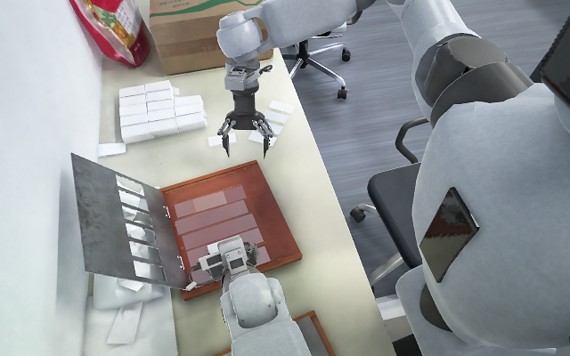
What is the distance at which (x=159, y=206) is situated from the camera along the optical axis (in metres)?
0.96

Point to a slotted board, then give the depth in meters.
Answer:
[115,246], 0.752 meters

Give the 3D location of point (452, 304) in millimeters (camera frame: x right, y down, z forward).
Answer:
(219, 166, 528)

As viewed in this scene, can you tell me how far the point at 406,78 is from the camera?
2.49m

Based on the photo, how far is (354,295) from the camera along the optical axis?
2.840ft

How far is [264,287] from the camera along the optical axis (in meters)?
0.60

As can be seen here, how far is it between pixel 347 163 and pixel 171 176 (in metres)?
1.18

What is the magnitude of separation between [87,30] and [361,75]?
1698mm

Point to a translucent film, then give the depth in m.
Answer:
(224, 230), 0.946 m

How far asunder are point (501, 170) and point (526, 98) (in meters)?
0.11

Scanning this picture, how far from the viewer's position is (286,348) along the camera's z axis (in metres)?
0.51

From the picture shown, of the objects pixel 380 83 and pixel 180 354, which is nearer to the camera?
pixel 180 354

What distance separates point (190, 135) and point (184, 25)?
13.17 inches

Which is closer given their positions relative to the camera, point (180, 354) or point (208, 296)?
point (180, 354)

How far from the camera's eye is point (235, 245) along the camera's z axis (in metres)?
0.68

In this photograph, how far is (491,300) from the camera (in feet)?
1.46

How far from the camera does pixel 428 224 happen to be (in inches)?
21.17

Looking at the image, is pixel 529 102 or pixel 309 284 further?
pixel 309 284

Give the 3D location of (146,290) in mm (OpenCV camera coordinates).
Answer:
(-288, 234, 839)
